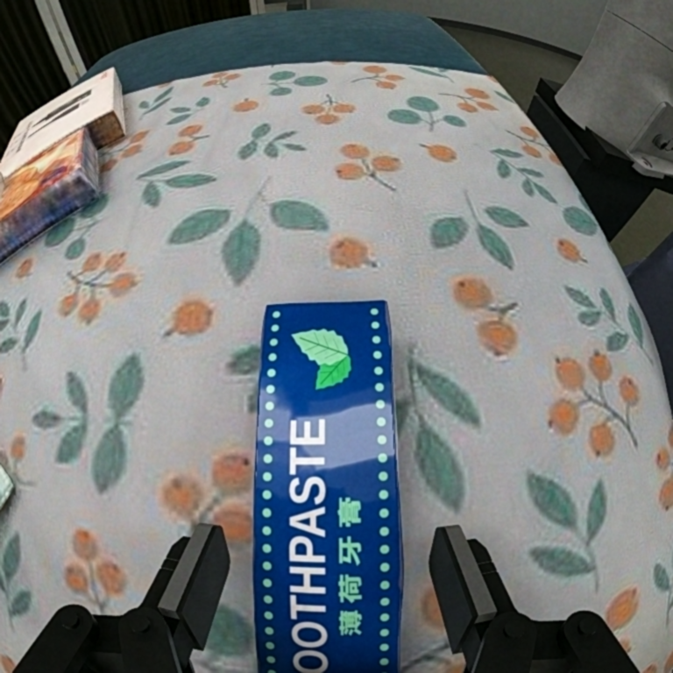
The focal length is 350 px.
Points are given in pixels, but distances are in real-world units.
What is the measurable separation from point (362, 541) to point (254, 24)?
73.5cm

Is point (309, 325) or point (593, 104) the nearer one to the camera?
point (309, 325)

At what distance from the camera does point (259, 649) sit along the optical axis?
0.09 meters

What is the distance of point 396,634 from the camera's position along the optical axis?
87 mm

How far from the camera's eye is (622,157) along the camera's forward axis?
9.40 inches

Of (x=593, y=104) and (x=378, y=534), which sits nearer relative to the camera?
(x=378, y=534)

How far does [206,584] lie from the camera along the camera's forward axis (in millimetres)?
75

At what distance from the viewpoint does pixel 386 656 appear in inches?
3.26

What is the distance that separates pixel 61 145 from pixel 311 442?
352 millimetres

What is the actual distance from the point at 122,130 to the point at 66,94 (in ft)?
0.65

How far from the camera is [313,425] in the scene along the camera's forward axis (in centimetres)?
12.0

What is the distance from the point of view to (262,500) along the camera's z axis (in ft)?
0.36

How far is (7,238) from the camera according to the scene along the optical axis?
19.8cm

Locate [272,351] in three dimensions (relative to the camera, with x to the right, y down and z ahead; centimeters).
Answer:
(-2.5, 0.6, 13.4)

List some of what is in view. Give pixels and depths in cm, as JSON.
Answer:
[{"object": "blue toothpaste box", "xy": [334, 397], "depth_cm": 12.5}, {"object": "white box", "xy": [67, 111], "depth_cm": 25.8}]

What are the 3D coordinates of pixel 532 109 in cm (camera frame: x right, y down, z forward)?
(25.8, -29.9, 33.6)

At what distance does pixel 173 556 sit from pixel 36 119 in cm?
52.6

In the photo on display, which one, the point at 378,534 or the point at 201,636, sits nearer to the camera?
the point at 201,636
